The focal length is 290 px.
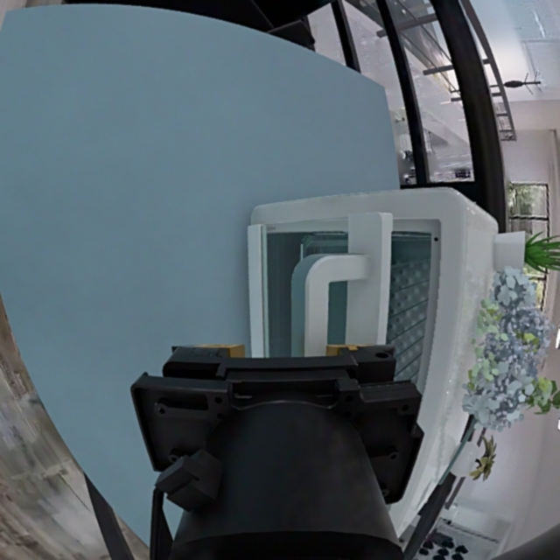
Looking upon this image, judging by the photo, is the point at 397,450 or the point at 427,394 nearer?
the point at 397,450

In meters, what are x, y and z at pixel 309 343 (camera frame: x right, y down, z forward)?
(0.016, 0.034, 0.150)

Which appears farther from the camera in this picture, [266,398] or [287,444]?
[266,398]

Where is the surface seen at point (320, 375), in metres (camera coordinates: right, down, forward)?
(0.013, 0.031, 0.089)

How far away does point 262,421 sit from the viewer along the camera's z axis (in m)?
0.07

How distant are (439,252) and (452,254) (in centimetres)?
1.6

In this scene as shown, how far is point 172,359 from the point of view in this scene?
0.319 ft

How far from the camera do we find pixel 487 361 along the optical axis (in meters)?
0.19

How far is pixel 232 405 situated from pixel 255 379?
1.1 centimetres

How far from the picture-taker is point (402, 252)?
440mm

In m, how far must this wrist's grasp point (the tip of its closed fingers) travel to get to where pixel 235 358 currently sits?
0.09

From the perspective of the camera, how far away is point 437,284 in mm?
199

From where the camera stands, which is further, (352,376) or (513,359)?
(513,359)

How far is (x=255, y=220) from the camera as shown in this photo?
0.35 metres

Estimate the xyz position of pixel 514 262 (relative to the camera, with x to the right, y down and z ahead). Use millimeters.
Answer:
(291, -22, 273)

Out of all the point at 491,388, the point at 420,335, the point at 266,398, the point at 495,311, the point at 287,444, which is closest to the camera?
the point at 287,444

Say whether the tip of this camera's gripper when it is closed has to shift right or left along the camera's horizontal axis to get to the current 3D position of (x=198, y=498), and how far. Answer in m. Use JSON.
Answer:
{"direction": "left", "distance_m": 0.019}

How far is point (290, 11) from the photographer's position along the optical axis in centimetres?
61.0

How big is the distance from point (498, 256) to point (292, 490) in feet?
1.23

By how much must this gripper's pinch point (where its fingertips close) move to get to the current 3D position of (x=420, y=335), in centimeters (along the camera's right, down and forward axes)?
(23.0, 4.1, 24.6)

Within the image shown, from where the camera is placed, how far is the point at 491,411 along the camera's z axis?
0.604ft

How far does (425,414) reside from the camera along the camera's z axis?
0.667ft

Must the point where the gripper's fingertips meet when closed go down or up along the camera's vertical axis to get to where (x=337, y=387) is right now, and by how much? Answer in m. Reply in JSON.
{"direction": "up", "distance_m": 0.017}

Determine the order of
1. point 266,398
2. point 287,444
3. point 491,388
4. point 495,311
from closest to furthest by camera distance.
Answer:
point 287,444 < point 266,398 < point 491,388 < point 495,311

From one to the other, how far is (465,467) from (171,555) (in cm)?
46.6

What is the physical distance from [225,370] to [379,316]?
10.0 cm

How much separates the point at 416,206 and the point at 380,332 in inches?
4.14
